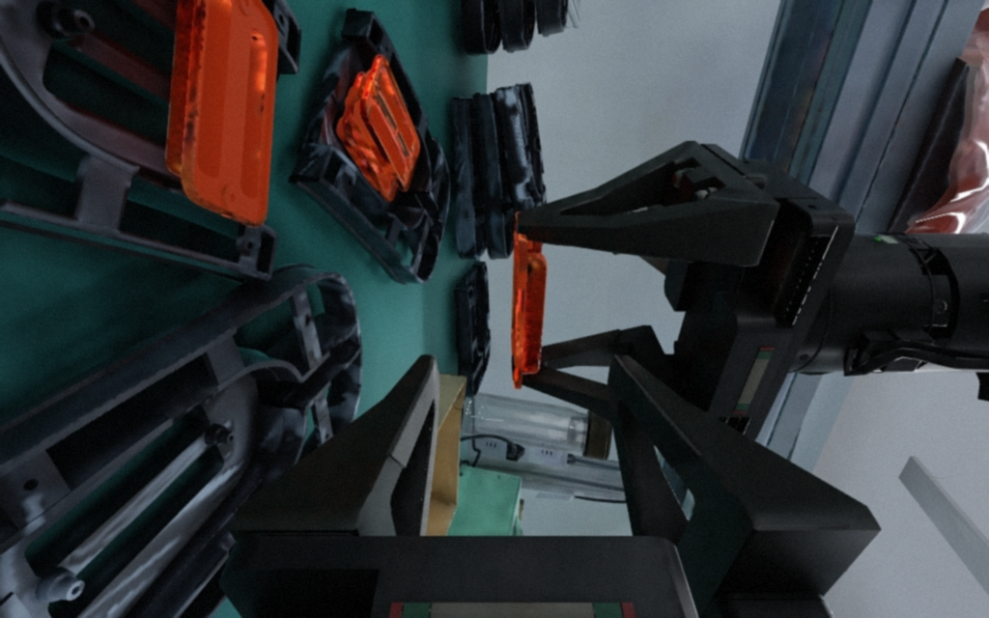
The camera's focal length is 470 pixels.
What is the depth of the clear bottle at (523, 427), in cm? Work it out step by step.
Actual size ~ 5.9 cm
Edges: (520, 445), (528, 400)
Size in the image = sqrt((528 - 520)**2 + (445 - 400)**2) = 46 px
Distance = focal length * actual size / size in the image = 470 * 5.9 / 46 = 60.3 cm
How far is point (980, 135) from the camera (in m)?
0.27
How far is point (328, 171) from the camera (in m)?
0.22
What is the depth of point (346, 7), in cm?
23.6
